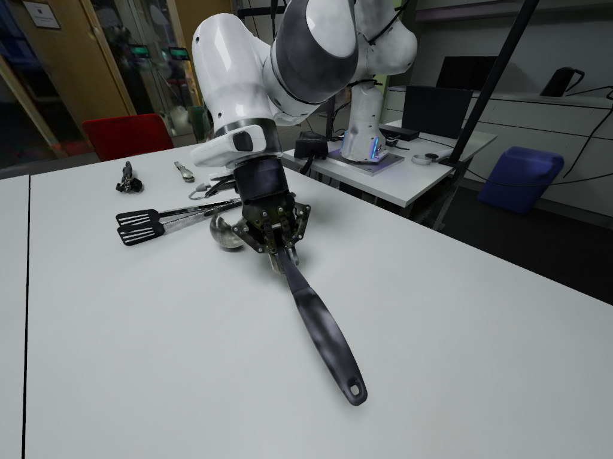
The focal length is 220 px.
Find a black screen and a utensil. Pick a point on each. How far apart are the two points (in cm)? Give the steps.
Black screen: pixel (434, 113), depth ≈ 122.6 cm
Utensil: pixel (218, 232), depth ≈ 44.9 cm
Gap in the image plane ≈ 112.1 cm
Depth gap = 122.6 - 44.9 = 77.7 cm
Straight-line distance = √(gap in the image plane² + depth gap²) = √(112.1² + 77.7²) = 136.4 cm
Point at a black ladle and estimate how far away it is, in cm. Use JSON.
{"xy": [319, 332], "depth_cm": 24.9}
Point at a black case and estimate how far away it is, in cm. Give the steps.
Location: (314, 141)
Edges: (294, 153), (328, 153)
Span in pixels = 328 - 294 = 34 px
Physical span ≈ 14.9 cm
Depth = focal length · physical span / span in pixels = 220 · 14.9 / 34 = 96.4 cm
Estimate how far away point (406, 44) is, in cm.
61.6
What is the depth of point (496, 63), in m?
0.703
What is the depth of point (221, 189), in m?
0.387
